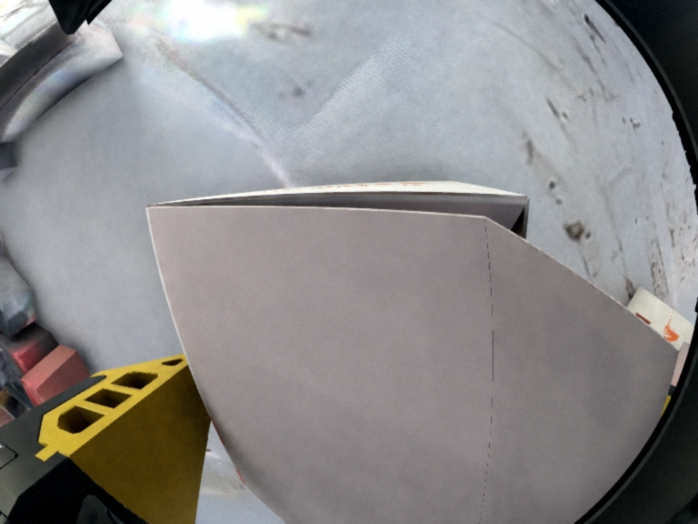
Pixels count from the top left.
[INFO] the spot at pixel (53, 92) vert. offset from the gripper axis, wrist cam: Up by 10 centimetres.
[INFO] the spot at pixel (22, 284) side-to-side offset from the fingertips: Left by 20 centimetres.
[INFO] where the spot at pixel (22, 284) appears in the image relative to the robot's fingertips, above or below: Above.
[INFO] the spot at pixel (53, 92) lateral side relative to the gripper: Left.
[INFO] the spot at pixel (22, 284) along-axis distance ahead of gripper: 3 centimetres.
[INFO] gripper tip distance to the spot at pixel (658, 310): 17 centimetres.
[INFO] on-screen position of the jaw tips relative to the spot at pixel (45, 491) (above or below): Above.
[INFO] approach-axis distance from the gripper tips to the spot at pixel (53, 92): 4 centimetres.
